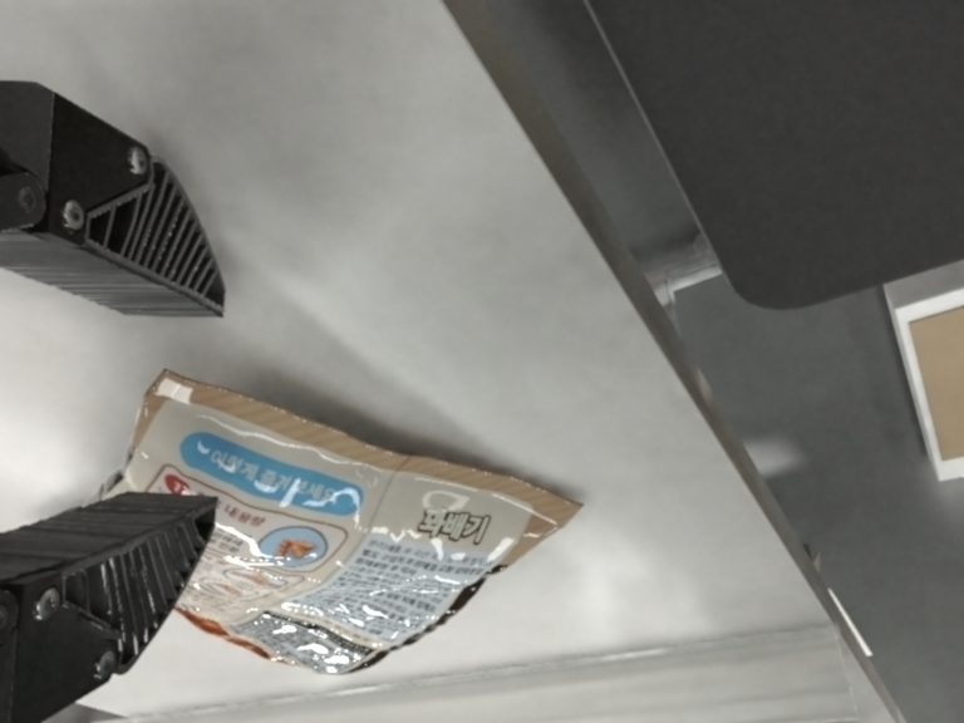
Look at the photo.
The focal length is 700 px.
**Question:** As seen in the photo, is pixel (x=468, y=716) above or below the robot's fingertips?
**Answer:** Below.

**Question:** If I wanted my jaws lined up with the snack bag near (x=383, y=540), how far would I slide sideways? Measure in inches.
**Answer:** Right 1.6 inches.

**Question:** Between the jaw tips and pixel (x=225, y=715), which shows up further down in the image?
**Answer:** Pixel (x=225, y=715).

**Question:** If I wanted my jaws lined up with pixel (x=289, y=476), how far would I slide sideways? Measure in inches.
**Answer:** Right 0.7 inches.

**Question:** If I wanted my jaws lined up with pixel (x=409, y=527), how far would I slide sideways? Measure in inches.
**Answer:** Right 2.0 inches.

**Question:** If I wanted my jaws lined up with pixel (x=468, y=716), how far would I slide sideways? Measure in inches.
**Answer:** Right 2.2 inches.

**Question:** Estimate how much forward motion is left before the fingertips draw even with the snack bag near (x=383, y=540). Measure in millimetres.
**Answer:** 71 millimetres.

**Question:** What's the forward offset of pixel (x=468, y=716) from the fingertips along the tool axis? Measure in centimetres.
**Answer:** 29.9 centimetres.

